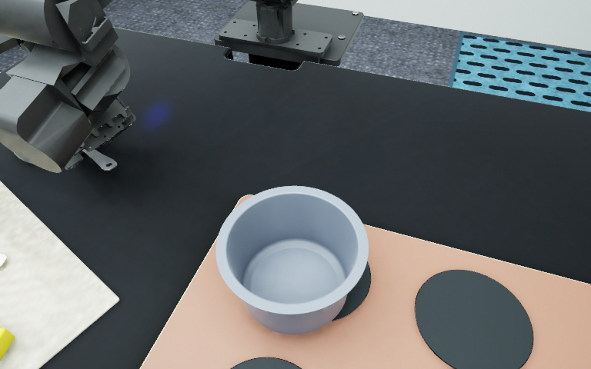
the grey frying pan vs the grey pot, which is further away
grey frying pan
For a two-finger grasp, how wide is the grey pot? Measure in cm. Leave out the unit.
12.7
